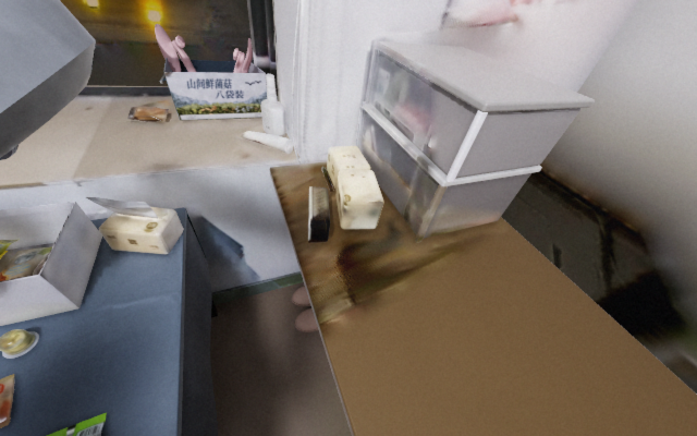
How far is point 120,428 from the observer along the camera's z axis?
42.5 centimetres

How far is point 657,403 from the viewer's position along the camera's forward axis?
17.82 inches

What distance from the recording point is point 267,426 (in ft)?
2.951

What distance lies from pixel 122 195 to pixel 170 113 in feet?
1.290

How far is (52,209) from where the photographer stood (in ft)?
1.936

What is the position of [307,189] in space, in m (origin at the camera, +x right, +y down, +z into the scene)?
(-0.117, -0.083, 0.756)

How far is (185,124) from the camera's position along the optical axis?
90.9 cm

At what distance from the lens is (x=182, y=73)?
83.1 centimetres

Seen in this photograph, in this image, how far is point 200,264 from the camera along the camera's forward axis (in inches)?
32.90

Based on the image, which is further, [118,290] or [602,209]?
[602,209]

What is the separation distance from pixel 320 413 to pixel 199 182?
88.9 cm

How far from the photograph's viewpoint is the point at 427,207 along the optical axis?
60.2 centimetres

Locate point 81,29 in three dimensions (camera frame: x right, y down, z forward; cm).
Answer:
(-9.6, -6.7, 9.5)

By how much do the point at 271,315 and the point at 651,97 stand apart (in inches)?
66.33

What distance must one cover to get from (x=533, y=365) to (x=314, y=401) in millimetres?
788

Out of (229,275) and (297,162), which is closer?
(297,162)

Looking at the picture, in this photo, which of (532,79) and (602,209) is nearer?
(532,79)

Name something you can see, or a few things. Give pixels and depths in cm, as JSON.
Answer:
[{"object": "storage bin", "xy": [489, 103], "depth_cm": 41.8}, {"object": "printed box", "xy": [197, 88], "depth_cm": 87.6}, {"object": "off-white rounded block", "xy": [352, 194], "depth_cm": 60.4}, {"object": "cream tissue pack", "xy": [122, 230], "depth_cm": 61.4}]
